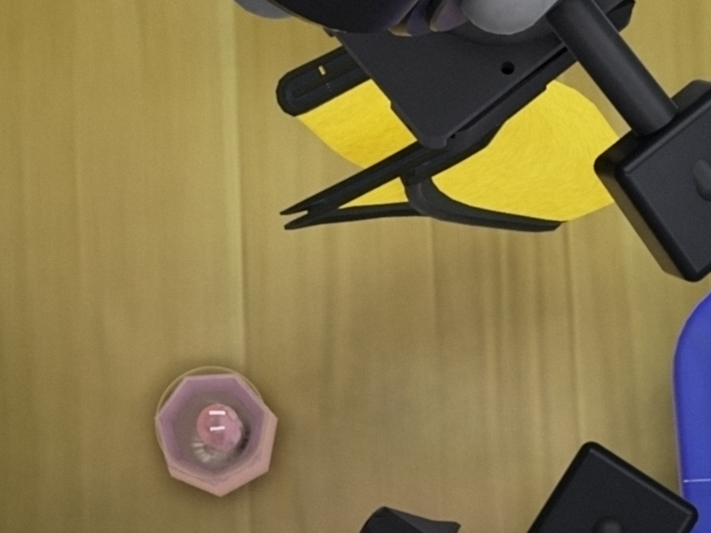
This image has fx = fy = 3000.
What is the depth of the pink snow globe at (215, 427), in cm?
115.2
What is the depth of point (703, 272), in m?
0.831
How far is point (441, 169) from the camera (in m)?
0.962
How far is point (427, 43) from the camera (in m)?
0.852
